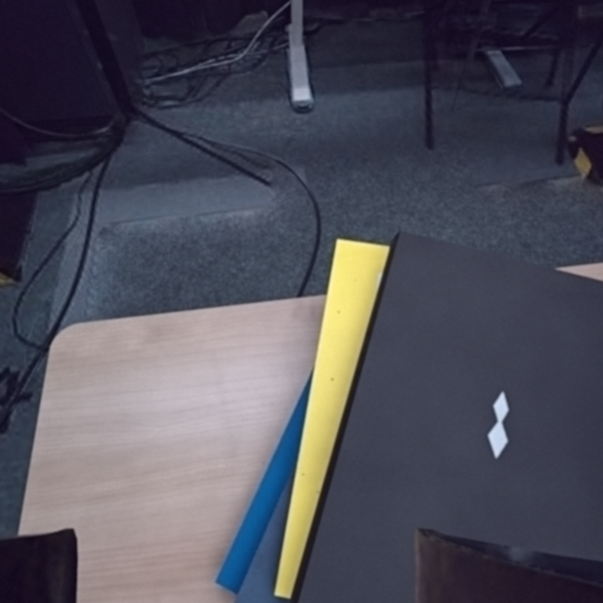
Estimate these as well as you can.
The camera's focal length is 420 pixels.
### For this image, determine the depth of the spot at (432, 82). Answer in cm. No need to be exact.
about 163cm

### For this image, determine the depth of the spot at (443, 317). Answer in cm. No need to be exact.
about 24cm

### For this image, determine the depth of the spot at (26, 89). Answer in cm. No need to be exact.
about 128cm

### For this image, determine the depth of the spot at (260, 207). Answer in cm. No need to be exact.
about 130cm

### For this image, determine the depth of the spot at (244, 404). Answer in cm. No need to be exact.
about 31cm

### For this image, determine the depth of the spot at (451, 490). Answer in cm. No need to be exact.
about 19cm

